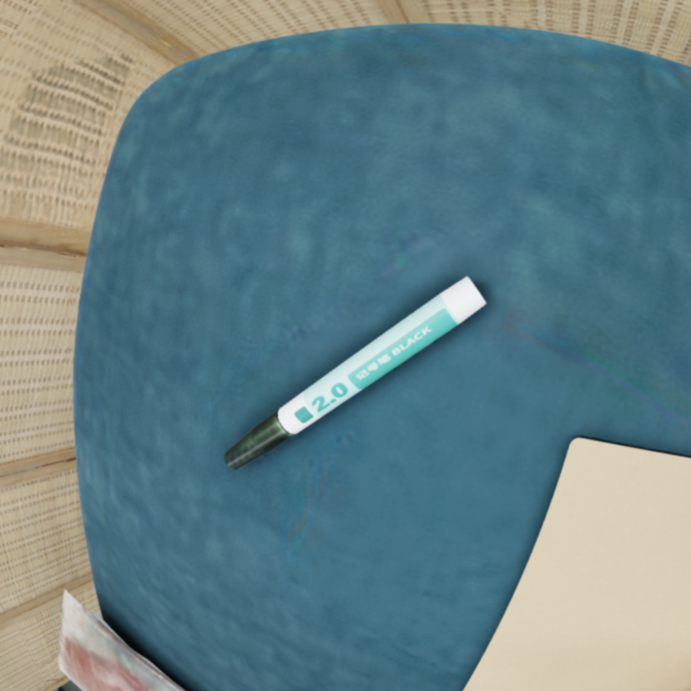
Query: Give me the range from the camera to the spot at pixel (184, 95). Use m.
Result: Approximately 0.222 metres.
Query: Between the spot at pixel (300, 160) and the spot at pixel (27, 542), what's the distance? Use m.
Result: Approximately 1.041 metres.
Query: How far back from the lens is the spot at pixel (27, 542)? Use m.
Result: Approximately 0.624 metres.
